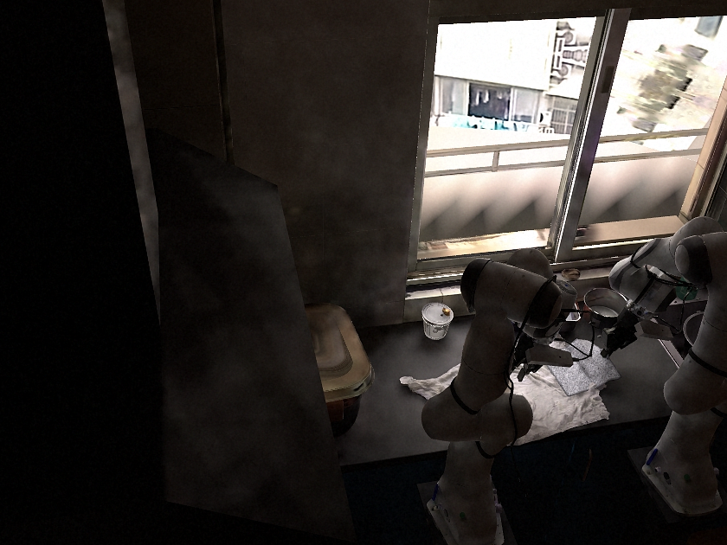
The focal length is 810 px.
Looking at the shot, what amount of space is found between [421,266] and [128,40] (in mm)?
1605

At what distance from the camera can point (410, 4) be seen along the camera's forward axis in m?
1.927

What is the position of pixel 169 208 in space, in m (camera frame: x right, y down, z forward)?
(-0.320, -0.105, 1.342)

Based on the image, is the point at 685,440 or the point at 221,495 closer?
the point at 221,495

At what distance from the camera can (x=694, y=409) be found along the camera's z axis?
1899mm

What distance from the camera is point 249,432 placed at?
41.77 inches

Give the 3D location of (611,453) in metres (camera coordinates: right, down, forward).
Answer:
(0.744, 0.544, 2.422)

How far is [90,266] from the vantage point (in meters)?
1.009

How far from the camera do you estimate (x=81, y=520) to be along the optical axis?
2.917ft

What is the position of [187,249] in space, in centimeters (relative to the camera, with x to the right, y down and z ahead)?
(-27.8, -3.6, 128.7)

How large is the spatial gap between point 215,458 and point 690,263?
1259mm

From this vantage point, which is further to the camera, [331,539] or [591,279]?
[591,279]

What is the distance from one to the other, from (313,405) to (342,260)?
1.216m

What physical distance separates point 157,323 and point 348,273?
4.428 feet

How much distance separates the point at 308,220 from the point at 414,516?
0.940 m

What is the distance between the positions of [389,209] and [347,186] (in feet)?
0.505

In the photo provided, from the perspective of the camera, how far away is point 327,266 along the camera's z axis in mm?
2383

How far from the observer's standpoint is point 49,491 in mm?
902

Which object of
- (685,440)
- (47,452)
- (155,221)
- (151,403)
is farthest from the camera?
(685,440)

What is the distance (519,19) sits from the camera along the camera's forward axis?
6.937 ft

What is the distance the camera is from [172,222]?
4.324 feet

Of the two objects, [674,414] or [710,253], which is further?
[674,414]

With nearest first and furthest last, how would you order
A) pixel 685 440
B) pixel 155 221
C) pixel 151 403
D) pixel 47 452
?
pixel 47 452 → pixel 151 403 → pixel 155 221 → pixel 685 440
